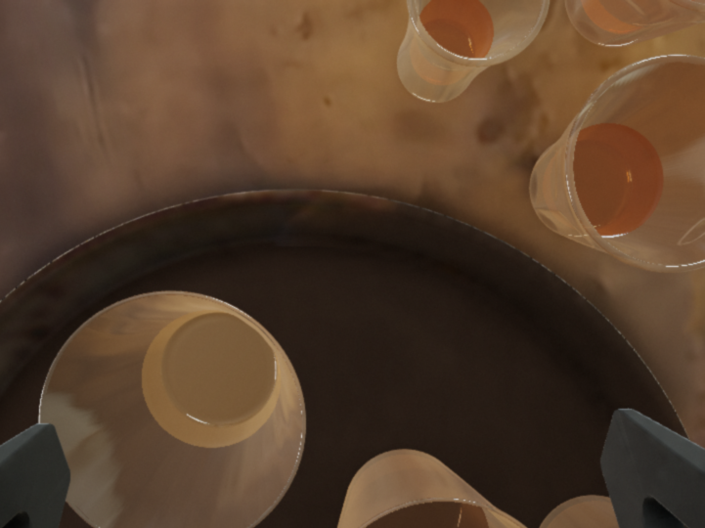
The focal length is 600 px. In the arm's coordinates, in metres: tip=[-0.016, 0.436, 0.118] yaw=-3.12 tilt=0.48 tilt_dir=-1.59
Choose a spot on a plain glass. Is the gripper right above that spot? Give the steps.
Plain glass: at (156, 417)
Spot straight below the gripper: (327, 332)
Offset right in the picture ~ -0.069 m
Offset up in the picture ~ -0.029 m
Picture right, in the arm's axes = (cos(yaw), sin(yaw)) = (cos(-3.12), sin(-3.12)) = (-1.000, -0.022)
Picture up, in the arm's axes = (-sin(yaw), cos(yaw)) = (0.022, -1.000)
Move = offset right * picture right + offset up * picture up = -0.069 * (-1.000, -0.022) + (-0.029) * (0.022, -1.000) = (0.068, 0.031) m
New position = tip + move = (-0.016, 0.436) + (0.068, 0.031) = (0.052, 0.467) m
Length of the move = sqrt(0.068**2 + 0.031**2) = 0.075 m
Lined up (within 0.02 m)? 0.075 >= 0.02, so no
